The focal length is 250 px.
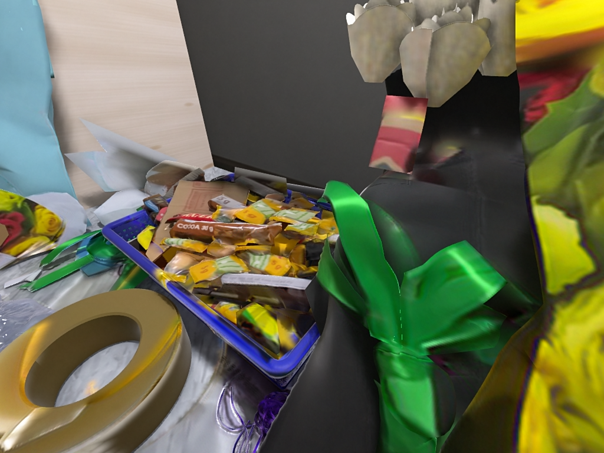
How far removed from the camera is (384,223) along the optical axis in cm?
13.6

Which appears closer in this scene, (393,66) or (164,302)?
(393,66)

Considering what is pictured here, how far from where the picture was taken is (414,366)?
4.01 inches

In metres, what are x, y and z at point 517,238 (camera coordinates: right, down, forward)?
(0.110, 0.006, 0.126)

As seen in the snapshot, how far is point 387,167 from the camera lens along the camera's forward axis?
146 millimetres

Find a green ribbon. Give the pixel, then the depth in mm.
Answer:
[105, 251], 368 mm

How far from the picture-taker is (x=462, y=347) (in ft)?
0.333

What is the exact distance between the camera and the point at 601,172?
74 mm

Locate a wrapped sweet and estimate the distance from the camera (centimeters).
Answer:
(262, 262), 26.2 centimeters

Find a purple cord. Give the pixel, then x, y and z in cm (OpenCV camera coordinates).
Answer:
(267, 418), at (-2.8, 15.5, 19.9)

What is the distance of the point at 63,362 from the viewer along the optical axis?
0.228 meters

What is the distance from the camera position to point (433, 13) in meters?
0.140

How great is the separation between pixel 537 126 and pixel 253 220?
0.792 ft

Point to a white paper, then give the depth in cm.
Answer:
[130,163], 48.1 cm

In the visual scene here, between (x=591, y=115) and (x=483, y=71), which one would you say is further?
(x=483, y=71)

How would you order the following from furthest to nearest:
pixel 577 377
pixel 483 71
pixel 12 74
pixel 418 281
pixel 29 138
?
pixel 29 138, pixel 12 74, pixel 483 71, pixel 418 281, pixel 577 377

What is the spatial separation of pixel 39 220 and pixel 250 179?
0.317 metres

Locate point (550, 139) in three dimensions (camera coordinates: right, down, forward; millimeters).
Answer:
(92, -32, 91)

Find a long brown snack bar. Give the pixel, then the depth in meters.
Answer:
(246, 235), 0.260 meters

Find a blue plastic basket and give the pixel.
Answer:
(288,369)

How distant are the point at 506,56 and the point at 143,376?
1.039 feet

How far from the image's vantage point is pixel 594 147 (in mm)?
77

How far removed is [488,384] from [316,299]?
110 millimetres
